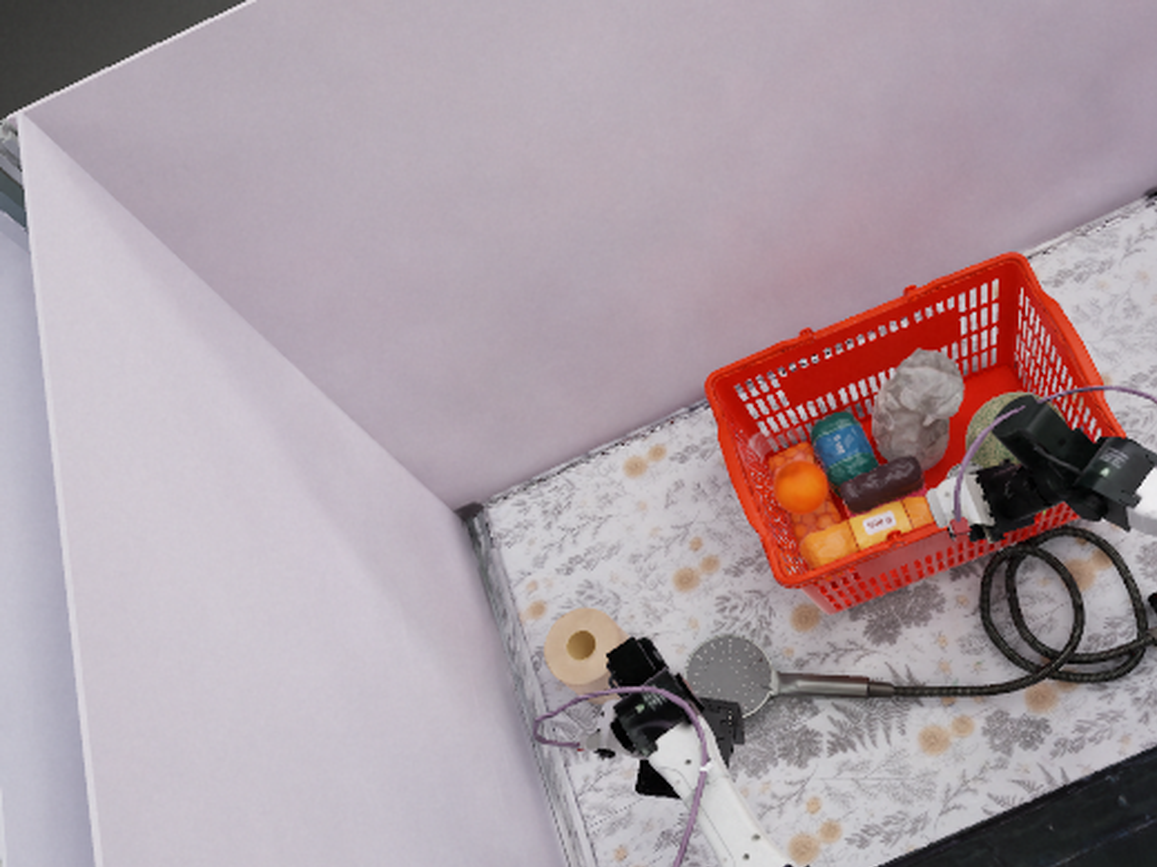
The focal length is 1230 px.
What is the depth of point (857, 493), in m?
1.640
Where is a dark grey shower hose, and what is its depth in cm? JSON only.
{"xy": [1064, 656], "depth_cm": 153.5}
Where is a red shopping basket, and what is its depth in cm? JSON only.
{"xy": [872, 573], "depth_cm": 156.4}
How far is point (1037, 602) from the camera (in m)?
1.630
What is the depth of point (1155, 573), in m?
1.610
